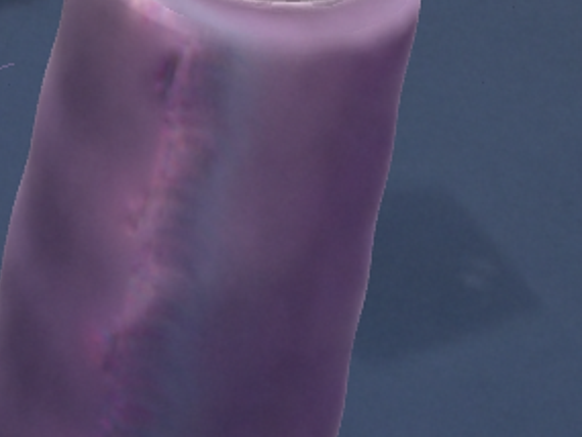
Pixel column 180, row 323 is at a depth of 19.7 inches.
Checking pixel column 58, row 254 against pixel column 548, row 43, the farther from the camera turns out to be pixel column 548, row 43.
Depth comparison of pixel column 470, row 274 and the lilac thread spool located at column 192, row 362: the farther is pixel column 470, row 274.
